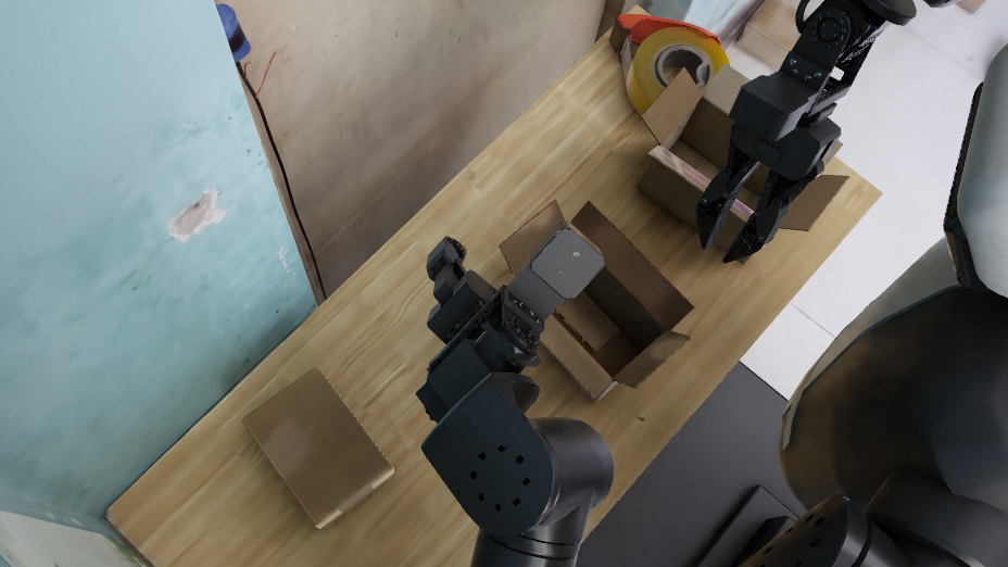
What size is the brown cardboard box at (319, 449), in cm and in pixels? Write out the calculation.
Real size: about 15.7 cm
Endpoints: (277, 393), (358, 502)
Size in pixels = sqrt((358 - 277)^2 + (502 - 393)^2) = 136 px
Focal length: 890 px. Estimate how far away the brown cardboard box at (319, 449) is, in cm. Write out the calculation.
Depth = focal length * real size / size in pixels = 890 * 15.7 / 136 = 102.7 cm
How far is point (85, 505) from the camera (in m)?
0.999
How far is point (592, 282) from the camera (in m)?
1.111
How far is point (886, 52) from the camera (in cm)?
217.6
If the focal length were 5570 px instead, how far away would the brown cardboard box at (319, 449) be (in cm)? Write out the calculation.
Depth = focal length * real size / size in pixels = 5570 * 15.7 / 136 = 643.0 cm
